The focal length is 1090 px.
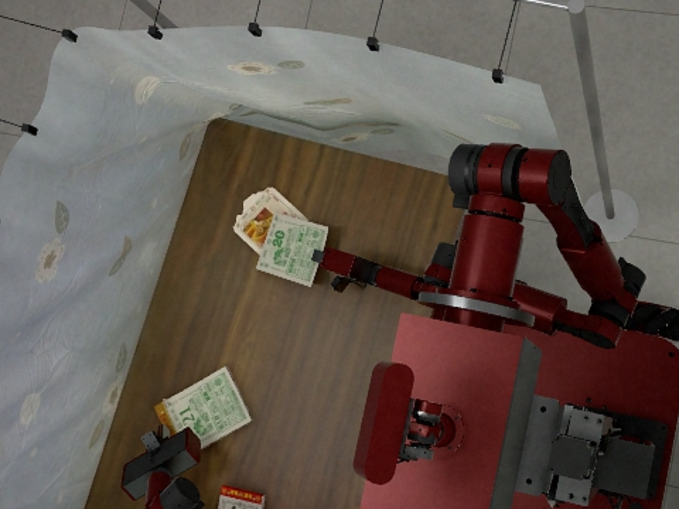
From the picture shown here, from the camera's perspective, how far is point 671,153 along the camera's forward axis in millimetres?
2837

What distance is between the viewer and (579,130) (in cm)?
290.9

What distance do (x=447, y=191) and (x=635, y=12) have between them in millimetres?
1040

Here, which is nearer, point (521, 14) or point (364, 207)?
point (364, 207)

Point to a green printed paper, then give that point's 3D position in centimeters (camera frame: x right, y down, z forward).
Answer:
[282,238], at (-12.0, -3.4, 226.9)

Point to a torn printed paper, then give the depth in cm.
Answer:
(252, 229), 231.5 cm

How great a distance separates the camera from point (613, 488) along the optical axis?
165.8cm

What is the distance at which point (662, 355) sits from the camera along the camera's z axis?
243.6 cm

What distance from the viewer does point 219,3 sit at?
128.12 inches

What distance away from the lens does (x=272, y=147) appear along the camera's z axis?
2333mm

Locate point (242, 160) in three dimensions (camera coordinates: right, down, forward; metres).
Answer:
(-0.210, -0.204, 2.348)

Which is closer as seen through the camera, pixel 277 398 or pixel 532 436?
pixel 532 436

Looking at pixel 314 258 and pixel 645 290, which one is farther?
pixel 645 290

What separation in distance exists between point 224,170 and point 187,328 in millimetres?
352

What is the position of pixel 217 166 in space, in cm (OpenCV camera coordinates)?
(-26.7, -19.3, 236.2)

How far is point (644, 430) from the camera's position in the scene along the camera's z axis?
2408mm

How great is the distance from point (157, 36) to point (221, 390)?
2.881ft

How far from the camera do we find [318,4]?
3167 mm

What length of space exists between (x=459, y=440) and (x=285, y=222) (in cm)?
86.8
